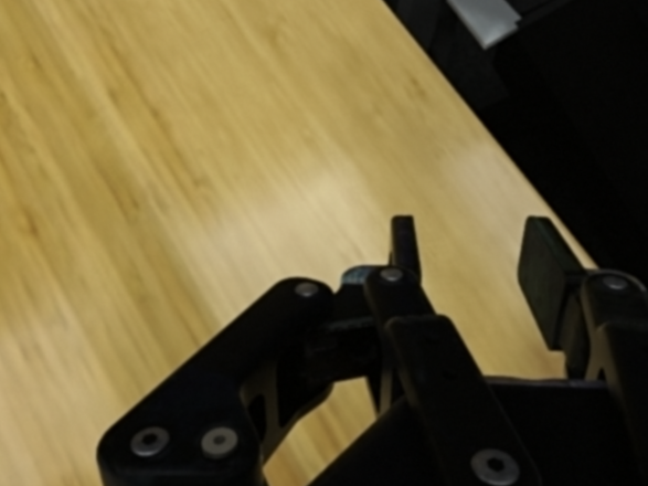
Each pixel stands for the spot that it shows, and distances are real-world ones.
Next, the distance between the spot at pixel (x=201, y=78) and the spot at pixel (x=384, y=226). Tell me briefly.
Best guess: 12.0 centimetres.

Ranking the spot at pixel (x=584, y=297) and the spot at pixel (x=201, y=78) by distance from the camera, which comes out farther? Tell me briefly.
That's the spot at pixel (x=201, y=78).

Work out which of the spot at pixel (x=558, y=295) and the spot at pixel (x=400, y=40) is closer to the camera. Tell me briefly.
The spot at pixel (x=558, y=295) is the nearer one.

